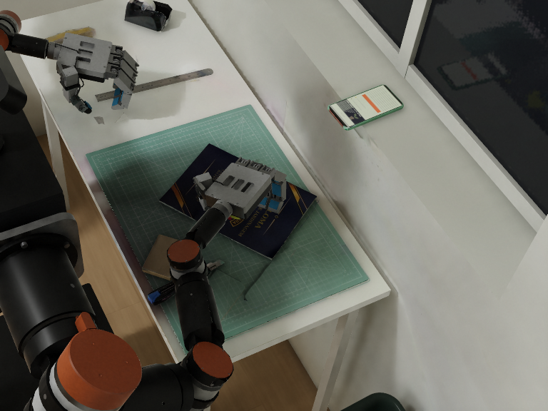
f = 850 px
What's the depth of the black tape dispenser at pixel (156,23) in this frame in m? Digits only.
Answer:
2.38
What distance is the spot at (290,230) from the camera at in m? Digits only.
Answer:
1.99
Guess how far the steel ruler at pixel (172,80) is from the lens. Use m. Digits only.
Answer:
2.28
